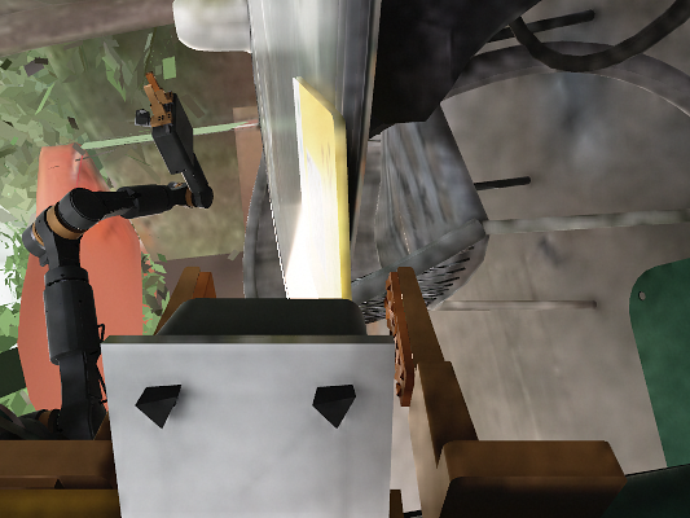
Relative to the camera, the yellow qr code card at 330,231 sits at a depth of 14 cm.
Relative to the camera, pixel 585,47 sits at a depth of 57 cm.
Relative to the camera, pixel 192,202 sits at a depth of 109 cm.
